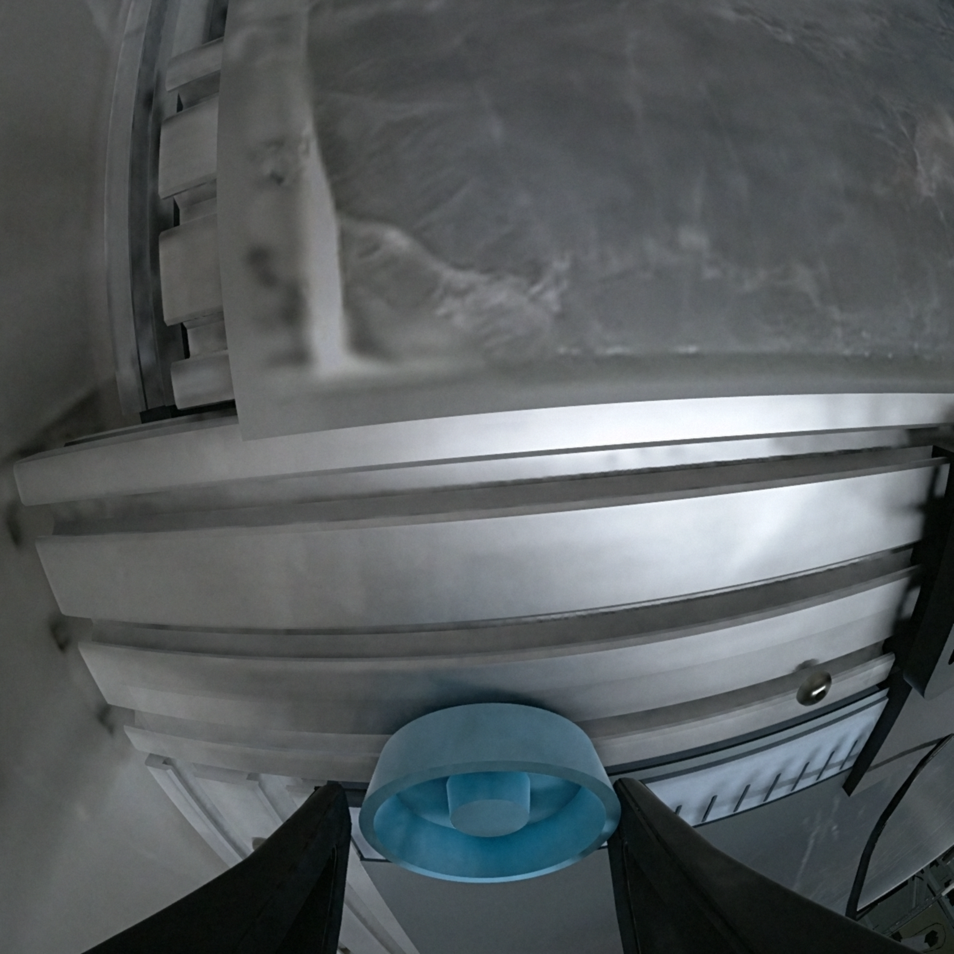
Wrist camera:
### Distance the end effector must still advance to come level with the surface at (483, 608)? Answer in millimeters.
9 mm

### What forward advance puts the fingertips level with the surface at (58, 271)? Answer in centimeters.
3.3 cm

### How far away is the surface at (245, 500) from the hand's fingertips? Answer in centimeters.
8.1 cm

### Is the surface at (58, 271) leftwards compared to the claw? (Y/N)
Y

